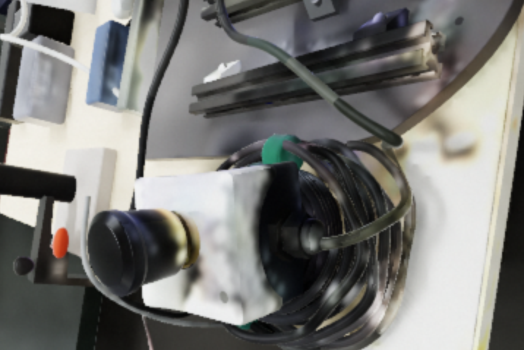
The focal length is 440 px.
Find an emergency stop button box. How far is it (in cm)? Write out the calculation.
Location: (231, 277)
Edges: (199, 172), (215, 319)
Span in pixels = √((215 - 199)² + (319 - 172)²) = 148 px
True span ≈ 7.3 cm
Depth = focal length × true span / span in pixels = 440 × 7.3 / 148 = 21.7 cm
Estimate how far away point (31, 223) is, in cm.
71.3
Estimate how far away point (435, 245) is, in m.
0.23
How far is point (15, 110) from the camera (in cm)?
65.6
